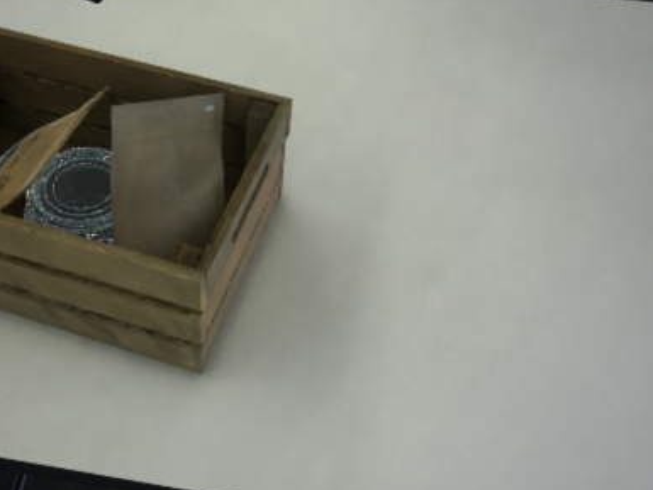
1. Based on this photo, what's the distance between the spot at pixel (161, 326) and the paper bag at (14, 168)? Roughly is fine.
Approx. 19 centimetres.
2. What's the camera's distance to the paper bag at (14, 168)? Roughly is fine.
Approx. 74 centimetres.
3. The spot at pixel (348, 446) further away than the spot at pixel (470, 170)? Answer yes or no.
No.
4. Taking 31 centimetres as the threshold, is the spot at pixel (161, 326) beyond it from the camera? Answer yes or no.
Yes.
